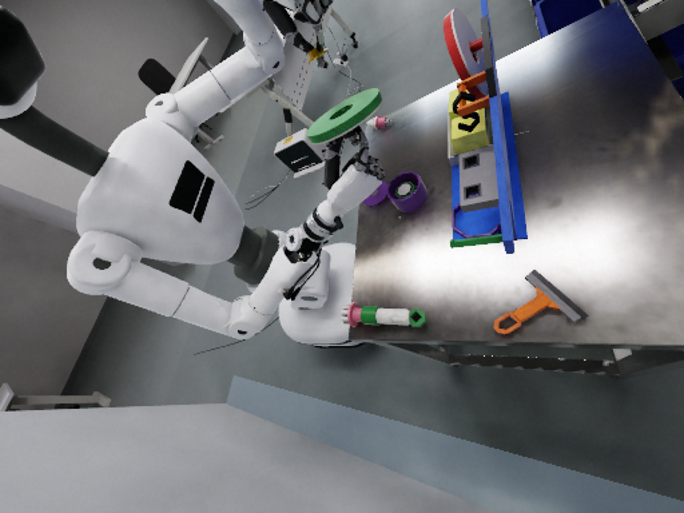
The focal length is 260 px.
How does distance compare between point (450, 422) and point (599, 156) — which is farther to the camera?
point (450, 422)

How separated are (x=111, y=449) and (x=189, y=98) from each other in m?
1.096

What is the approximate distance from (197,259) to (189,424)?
0.975 meters

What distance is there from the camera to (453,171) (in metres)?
0.524

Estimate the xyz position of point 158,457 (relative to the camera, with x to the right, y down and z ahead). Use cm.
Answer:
(-58.9, 64.5, 83.5)

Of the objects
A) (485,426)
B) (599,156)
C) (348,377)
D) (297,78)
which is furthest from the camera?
(297,78)

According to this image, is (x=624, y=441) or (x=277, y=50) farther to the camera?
(x=624, y=441)

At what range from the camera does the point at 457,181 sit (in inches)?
20.10

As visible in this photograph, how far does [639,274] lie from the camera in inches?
12.65

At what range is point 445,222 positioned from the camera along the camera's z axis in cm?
49.7

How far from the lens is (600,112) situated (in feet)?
1.366

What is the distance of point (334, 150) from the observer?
482 mm

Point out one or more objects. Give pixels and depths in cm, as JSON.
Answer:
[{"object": "round brush", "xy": [348, 310], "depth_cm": 49.3}, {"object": "purple cylinder", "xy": [420, 198], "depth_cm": 52.5}, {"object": "scrubber", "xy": [374, 317], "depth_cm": 46.8}, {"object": "caddy", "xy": [482, 175], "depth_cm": 35.7}, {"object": "squeegee", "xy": [539, 282], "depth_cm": 36.7}]

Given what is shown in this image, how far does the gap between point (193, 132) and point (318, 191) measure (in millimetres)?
1370

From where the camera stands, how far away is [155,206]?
1.749 ft

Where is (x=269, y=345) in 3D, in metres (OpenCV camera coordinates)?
(-0.476, 0.580, 1.700)

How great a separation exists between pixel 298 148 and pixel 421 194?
1741 millimetres

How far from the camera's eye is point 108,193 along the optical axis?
48.7 cm
